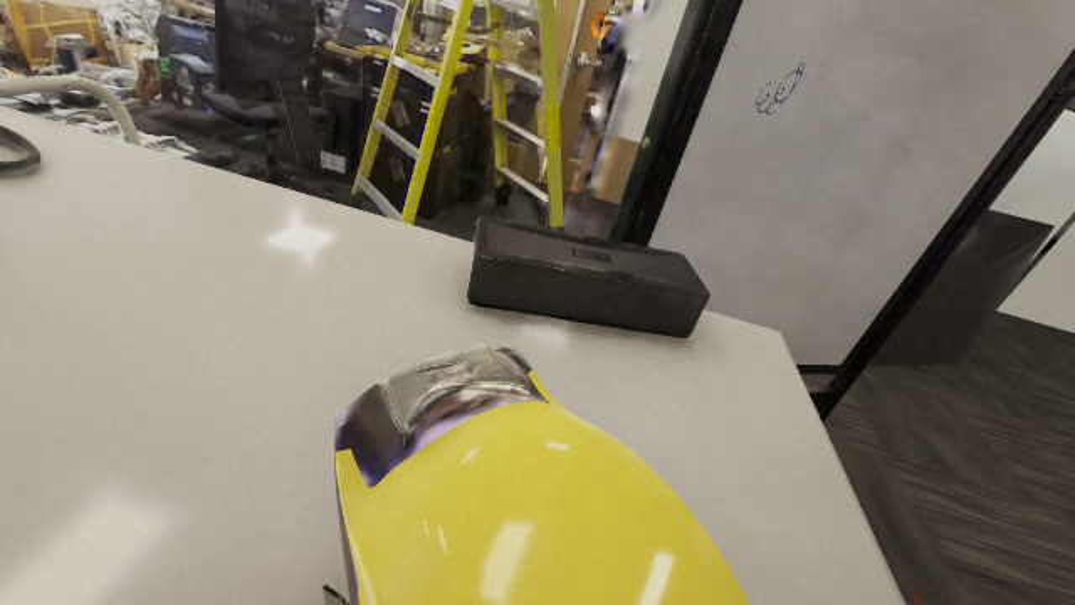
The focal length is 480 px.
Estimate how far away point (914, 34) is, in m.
0.62
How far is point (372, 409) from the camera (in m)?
0.08
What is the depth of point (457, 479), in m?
0.07
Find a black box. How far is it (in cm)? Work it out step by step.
Position in the image: (548, 261)
Opposite edges: (470, 259), (708, 299)
Apparent span = sqrt((708 - 470)^2 + (299 - 259)^2) = 241 px
Actual span: about 12.2 cm
Distance = focal length * actual span / apparent span = 480 * 12.2 / 241 = 24.3 cm
